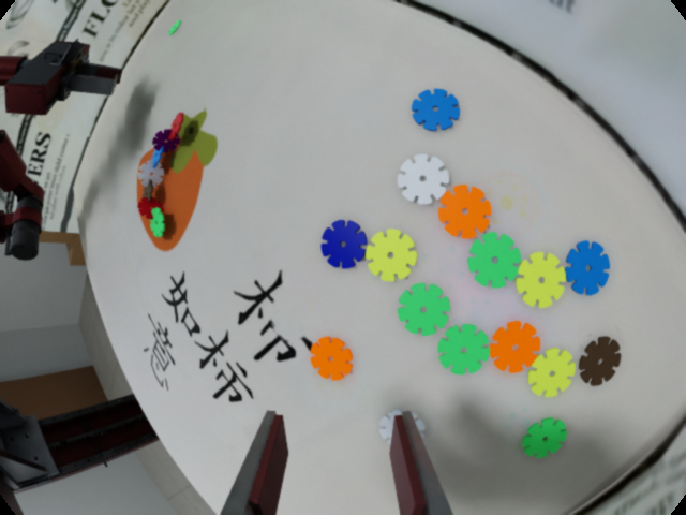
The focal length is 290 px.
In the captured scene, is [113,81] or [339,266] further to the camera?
[113,81]

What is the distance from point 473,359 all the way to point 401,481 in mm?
103

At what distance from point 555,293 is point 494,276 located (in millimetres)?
41

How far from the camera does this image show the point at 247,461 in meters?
0.069

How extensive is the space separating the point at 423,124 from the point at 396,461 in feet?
0.609

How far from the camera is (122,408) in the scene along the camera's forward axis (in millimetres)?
537

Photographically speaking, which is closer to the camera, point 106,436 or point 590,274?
point 590,274

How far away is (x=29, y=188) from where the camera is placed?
303 mm

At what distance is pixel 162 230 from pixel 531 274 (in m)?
0.329

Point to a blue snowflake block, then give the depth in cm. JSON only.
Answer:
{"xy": [426, 97], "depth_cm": 16.9}

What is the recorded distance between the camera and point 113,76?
267mm

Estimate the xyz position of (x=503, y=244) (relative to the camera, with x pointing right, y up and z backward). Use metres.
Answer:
(0.094, 0.008, -0.151)

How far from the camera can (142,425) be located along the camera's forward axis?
0.544 meters

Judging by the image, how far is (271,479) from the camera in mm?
70

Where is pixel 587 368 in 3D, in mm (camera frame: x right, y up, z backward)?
(154, -70, -124)

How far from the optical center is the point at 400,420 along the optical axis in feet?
0.303

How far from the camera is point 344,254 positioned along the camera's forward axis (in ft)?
0.629

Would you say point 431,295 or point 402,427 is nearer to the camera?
point 402,427
